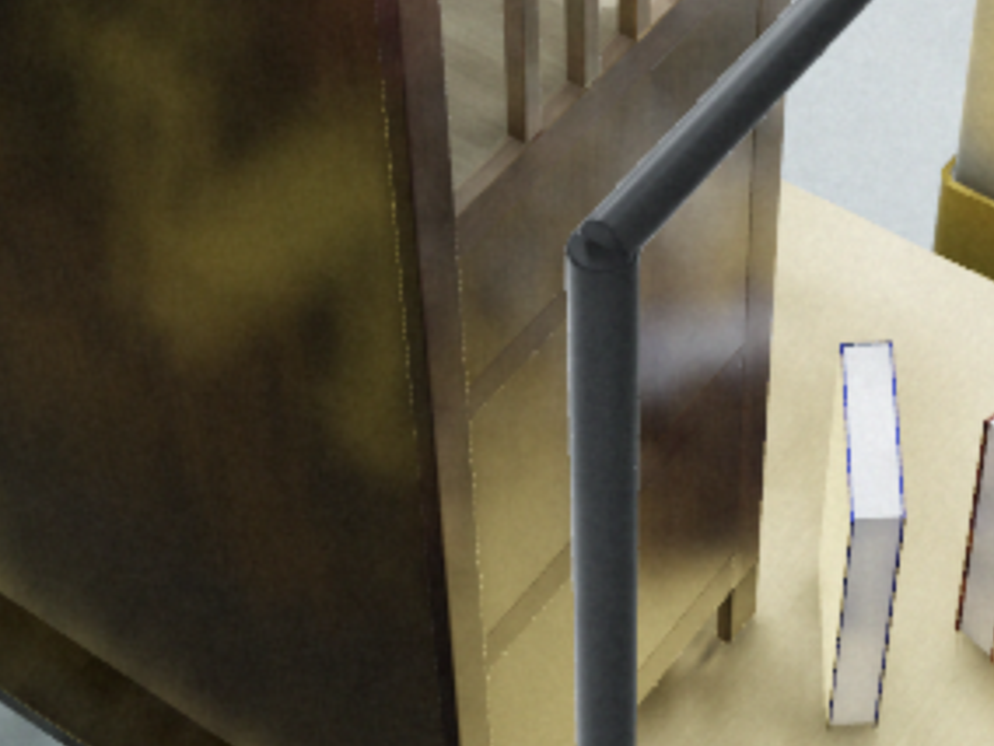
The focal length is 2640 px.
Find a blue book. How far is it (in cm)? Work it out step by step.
Pixel: (855, 691)
Endpoints: (843, 724), (881, 340)
Span in the image = sqrt((881 - 843)^2 + (724 - 340)^2) = 386 px
Physical span: about 29.3 cm
Depth = focal length * physical span / span in the image = 2640 * 29.3 / 386 = 200.4 cm
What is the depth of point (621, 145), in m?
1.466
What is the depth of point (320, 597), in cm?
162.2
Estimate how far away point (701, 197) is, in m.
1.594
